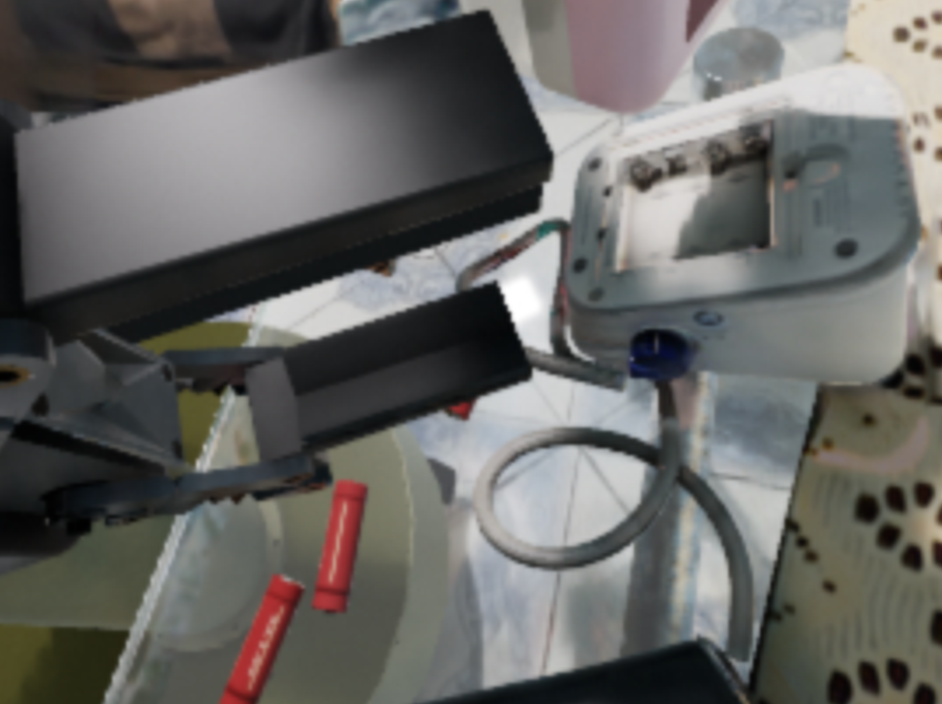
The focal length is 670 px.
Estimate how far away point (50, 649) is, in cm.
74.9
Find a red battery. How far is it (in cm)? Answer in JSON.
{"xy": [271, 628], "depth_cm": 26.0}
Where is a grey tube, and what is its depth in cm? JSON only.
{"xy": [663, 366], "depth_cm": 24.0}
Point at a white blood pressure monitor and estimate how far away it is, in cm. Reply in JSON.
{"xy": [817, 236], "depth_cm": 21.1}
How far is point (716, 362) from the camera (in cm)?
25.6
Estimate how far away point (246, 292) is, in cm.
8.0
